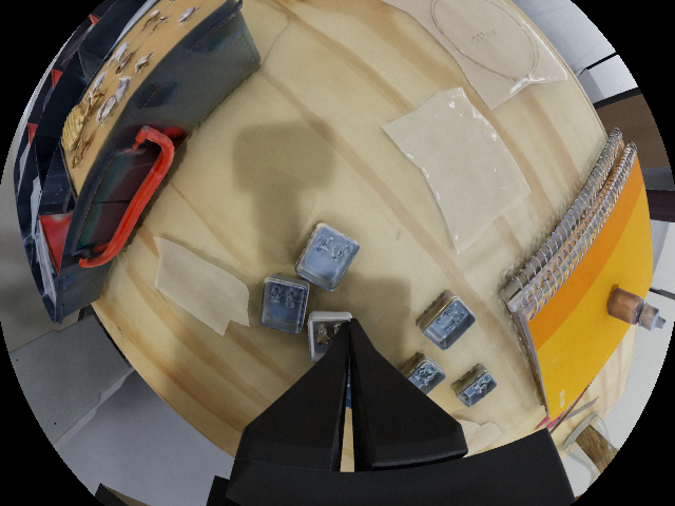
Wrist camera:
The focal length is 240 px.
Which one's further back, the spot at pixel x=274, y=162 or the organizer case located at x=168, y=91?
[1] the spot at pixel x=274, y=162 [2] the organizer case located at x=168, y=91
[1] the spot at pixel x=274, y=162
Depth reading at the orange spiral notebook located at x=573, y=319?
[1] 6.0cm [2] 12.9cm [3] 8.8cm
[3] 8.8cm
How far back from the lens is the grey earring box located at x=477, y=390?
[1] 20.7cm [2] 11.3cm
[2] 11.3cm
Hey, which is nearer the camera, the spot at pixel x=249, y=356 or the plastic bag located at x=473, y=147?
[1] the plastic bag located at x=473, y=147 [2] the spot at pixel x=249, y=356
[1] the plastic bag located at x=473, y=147
Check which of the spot at pixel x=548, y=396 and the spot at pixel x=79, y=250 is farther from the camera.
[1] the spot at pixel x=548, y=396 [2] the spot at pixel x=79, y=250
[1] the spot at pixel x=548, y=396
distance from camera to the spot at pixel x=372, y=2?
[1] 4.2cm [2] 8.3cm
[2] 8.3cm
